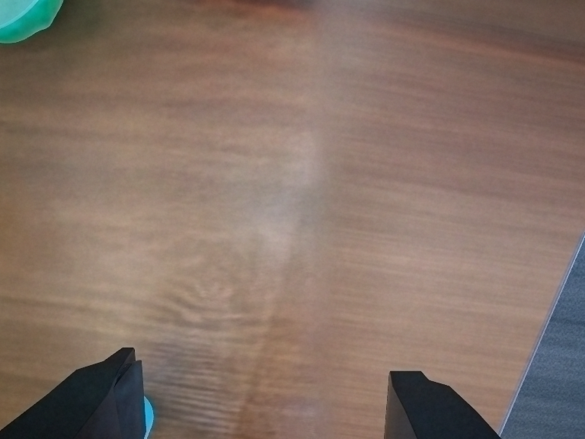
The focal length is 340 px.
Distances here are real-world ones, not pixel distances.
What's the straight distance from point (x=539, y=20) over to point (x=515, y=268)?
9.6 cm
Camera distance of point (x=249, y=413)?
16.4 cm
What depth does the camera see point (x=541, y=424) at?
112.8 cm
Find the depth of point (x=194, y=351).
15.5 cm
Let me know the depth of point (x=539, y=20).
12.0 cm
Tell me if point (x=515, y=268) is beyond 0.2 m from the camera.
No
